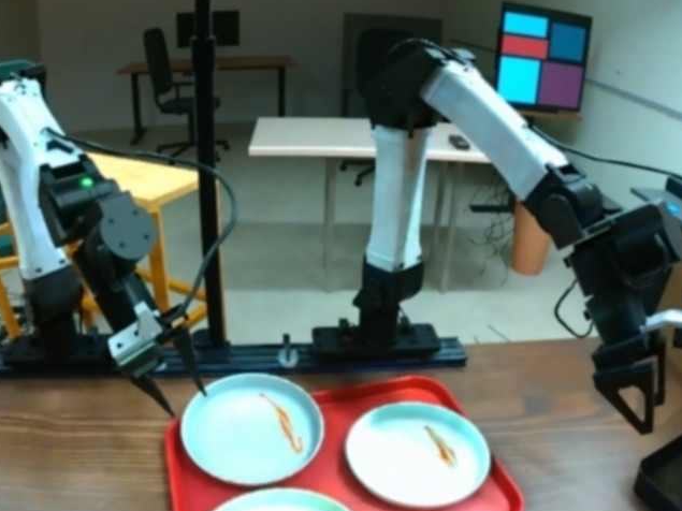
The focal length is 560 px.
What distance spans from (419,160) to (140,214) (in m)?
0.368

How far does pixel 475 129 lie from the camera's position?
61.2 centimetres

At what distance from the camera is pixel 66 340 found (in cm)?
76.8

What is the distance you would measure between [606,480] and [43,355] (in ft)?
2.767

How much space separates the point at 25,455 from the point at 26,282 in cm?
24.5

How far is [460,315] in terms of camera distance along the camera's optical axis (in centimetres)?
244.5

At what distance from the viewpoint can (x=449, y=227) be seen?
96.94 inches

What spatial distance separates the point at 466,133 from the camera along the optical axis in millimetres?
622

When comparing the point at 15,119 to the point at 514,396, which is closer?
the point at 15,119

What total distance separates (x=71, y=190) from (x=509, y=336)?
81.63 inches

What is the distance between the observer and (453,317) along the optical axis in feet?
7.960

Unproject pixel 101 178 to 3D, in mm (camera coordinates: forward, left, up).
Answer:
(564, 257, 86)

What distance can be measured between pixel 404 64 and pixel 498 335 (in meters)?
1.867

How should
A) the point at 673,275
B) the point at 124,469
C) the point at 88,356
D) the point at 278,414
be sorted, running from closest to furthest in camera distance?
the point at 124,469, the point at 278,414, the point at 88,356, the point at 673,275

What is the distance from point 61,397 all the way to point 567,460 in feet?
2.434

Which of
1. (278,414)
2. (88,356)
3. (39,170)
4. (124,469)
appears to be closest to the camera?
(39,170)

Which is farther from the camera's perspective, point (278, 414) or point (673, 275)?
point (673, 275)

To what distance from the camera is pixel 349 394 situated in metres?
0.791

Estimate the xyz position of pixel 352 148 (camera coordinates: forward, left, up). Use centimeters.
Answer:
(211.7, -4.6, 40.8)

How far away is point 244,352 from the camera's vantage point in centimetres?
85.4

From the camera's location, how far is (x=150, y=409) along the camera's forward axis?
750 millimetres

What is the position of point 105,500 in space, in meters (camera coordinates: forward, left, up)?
(0.592, 0.285, -0.294)

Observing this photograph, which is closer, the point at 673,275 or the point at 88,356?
the point at 88,356
